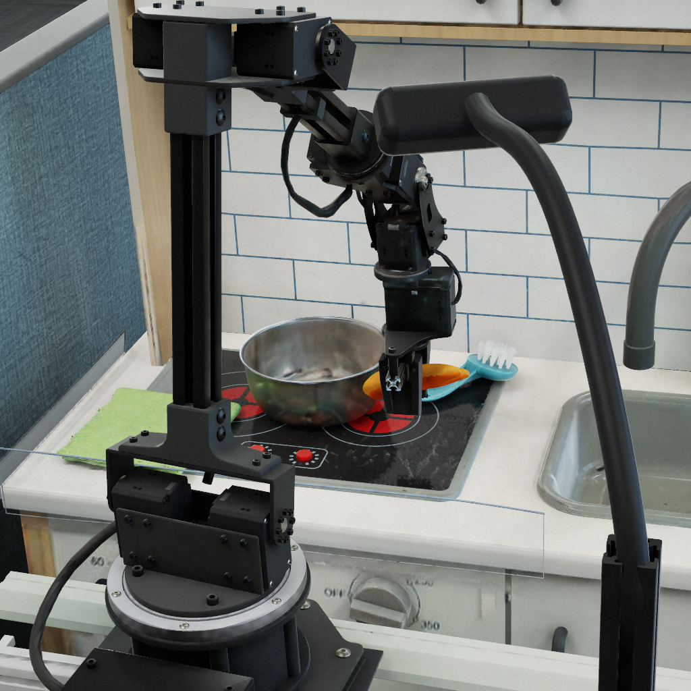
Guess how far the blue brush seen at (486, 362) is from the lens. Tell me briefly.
Around 1258 millimeters.
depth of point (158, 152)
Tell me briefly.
Somewhere near 1286 millimeters.
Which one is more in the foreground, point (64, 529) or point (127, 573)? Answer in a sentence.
That's point (127, 573).
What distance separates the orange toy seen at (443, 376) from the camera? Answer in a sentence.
It's roughly 1124 millimeters from the lens.
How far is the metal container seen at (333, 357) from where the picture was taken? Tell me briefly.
About 1280 millimeters.
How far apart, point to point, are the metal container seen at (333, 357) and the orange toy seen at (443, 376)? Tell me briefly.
~175 millimeters
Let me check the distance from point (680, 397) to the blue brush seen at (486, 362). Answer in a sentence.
I get 153 millimeters.
